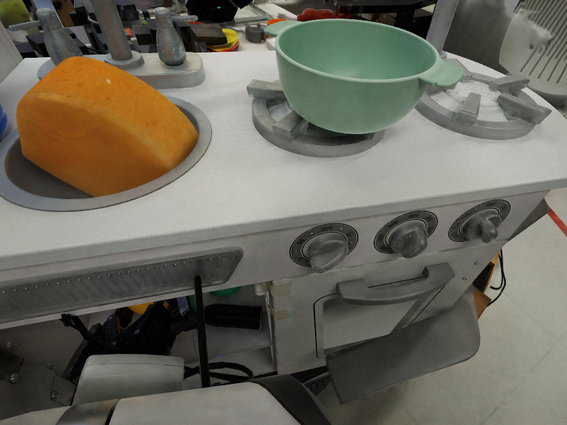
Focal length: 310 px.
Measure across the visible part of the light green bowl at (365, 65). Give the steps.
Physical span ≈ 12.2 cm
Edges: (279, 76), (462, 76)
Span in pixels = 462 - 279 = 183 px
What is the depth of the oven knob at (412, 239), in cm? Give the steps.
Physical span ≈ 3.3 cm
Edges: (392, 249), (427, 232)
Span in pixels = √((427 - 392)² + (249 - 232)²) = 39 px
Distance = focal length × physical span / span in pixels = 310 × 3.3 / 39 = 26.2 cm
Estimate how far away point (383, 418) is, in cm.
88.5
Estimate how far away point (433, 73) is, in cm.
19.9
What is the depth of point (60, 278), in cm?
20.2
